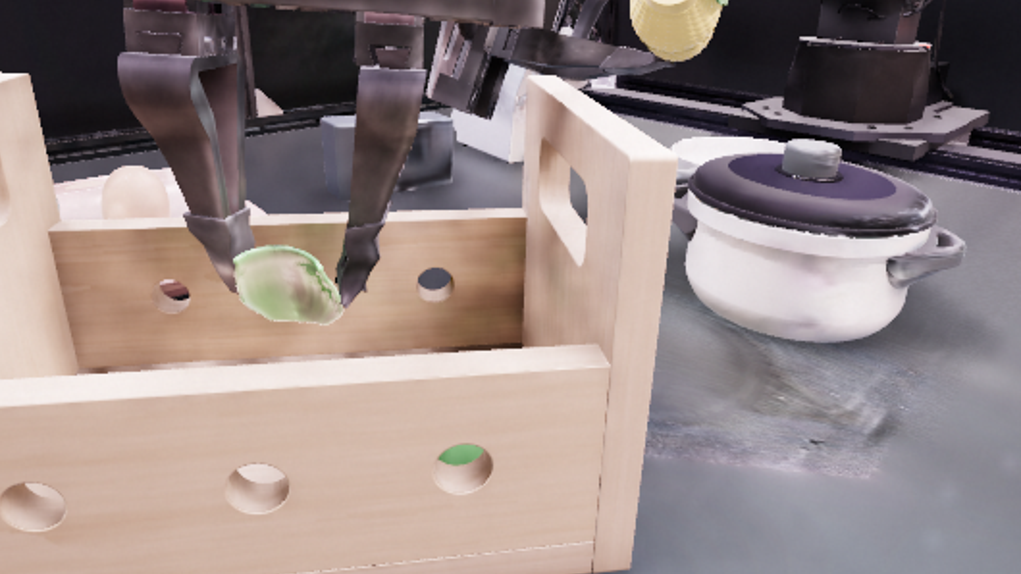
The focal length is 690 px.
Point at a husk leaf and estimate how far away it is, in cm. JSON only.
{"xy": [299, 293], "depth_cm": 23.6}
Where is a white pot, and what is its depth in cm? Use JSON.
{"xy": [733, 274], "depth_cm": 34.1}
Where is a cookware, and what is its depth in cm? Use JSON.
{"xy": [815, 187], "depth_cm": 33.5}
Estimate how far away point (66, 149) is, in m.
0.601
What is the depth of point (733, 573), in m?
0.208
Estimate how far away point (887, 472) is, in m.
0.252
